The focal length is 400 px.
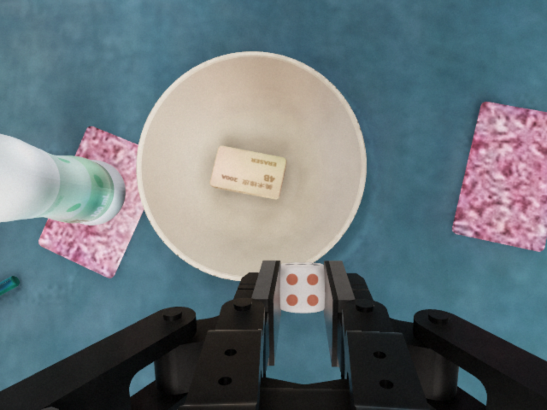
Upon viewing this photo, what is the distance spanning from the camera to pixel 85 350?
0.092 m

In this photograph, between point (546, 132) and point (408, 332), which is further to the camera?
point (546, 132)

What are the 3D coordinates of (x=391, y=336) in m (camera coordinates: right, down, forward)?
(0.025, 0.028, 0.085)

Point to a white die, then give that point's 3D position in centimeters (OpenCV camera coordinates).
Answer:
(310, 290), at (1.4, 3.2, 14.8)

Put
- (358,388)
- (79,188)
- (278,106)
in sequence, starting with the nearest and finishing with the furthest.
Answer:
(358,388) → (79,188) → (278,106)

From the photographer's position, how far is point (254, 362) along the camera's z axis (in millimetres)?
77

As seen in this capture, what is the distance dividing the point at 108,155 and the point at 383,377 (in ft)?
0.775

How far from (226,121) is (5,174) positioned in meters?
0.121

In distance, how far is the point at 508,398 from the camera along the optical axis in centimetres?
8.0

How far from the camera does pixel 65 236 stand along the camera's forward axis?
0.260 m

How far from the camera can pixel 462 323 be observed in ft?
0.328

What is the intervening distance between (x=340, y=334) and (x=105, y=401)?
0.199ft

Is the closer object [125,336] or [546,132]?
[125,336]

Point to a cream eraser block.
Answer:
[266,173]

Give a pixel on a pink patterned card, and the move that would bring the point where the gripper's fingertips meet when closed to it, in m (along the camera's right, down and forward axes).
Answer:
[503, 137], offset (0.132, -0.074, 0.096)

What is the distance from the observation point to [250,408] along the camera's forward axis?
61 millimetres

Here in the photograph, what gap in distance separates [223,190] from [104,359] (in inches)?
6.66

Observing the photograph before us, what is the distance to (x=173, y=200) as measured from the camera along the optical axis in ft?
0.746

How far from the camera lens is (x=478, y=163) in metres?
0.245

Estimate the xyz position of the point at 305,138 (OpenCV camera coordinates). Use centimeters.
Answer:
(1.9, -4.0, 24.3)
